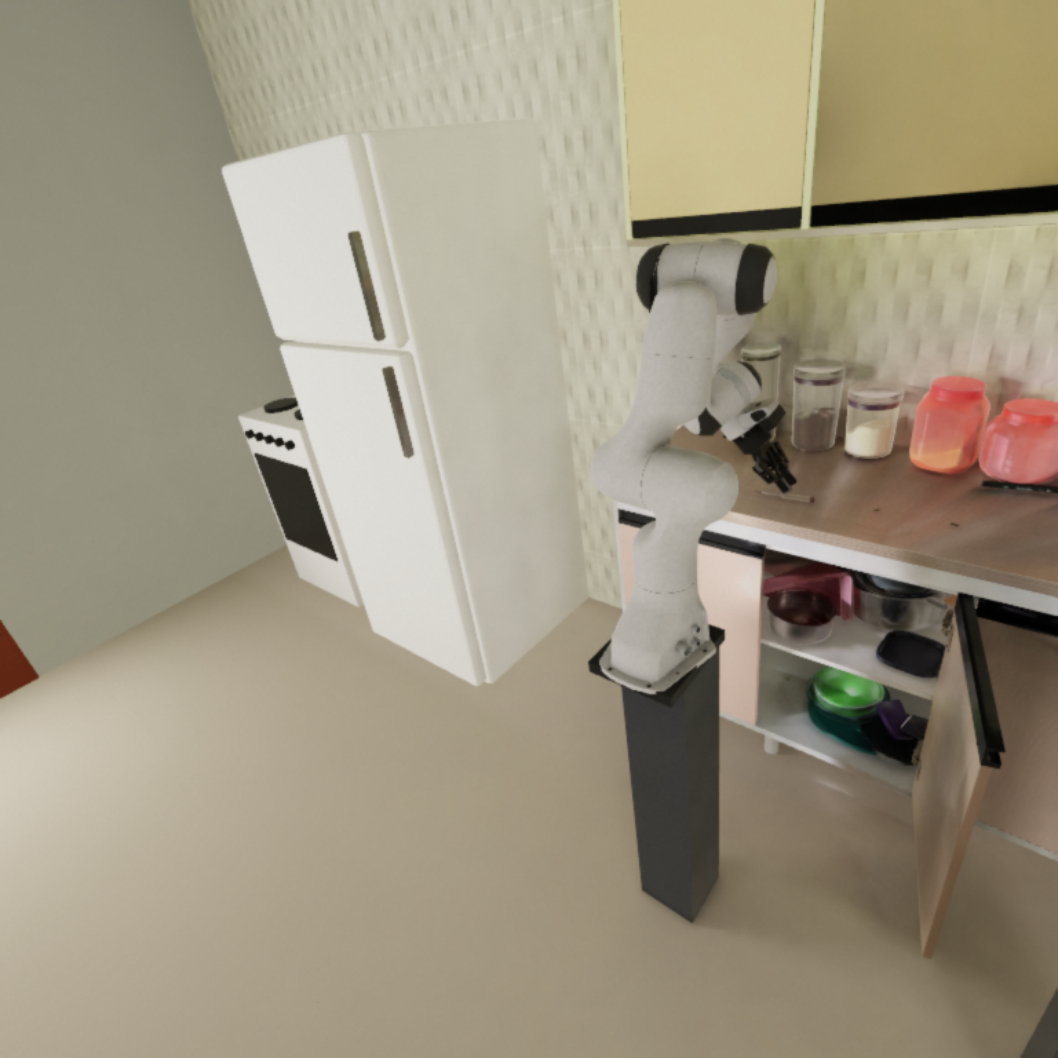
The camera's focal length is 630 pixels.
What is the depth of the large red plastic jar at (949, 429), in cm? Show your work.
Actual size ≈ 16.4 cm
Opposite edges: (942, 472), (954, 402)
Size in the image = √((954 - 942)² + (472 - 402)²) = 71 px
Depth = focal length · actual size / size in the image = 630 · 16.4 / 71 = 145.5 cm
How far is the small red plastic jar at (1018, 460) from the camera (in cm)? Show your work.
Actual size ≈ 12.7 cm
Opposite edges: (1015, 483), (1025, 424)
Size in the image = √((1025 - 1015)² + (483 - 424)²) = 60 px
Depth = focal length · actual size / size in the image = 630 · 12.7 / 60 = 133.3 cm
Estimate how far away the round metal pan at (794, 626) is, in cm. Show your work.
Actual size ≈ 16.8 cm
Opposite edges: (768, 615), (836, 615)
Size in the image = 836 - 768 = 68 px
Depth = focal length · actual size / size in the image = 630 · 16.8 / 68 = 155.6 cm
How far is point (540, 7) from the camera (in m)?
1.712
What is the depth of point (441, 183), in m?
1.633
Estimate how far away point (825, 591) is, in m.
1.642
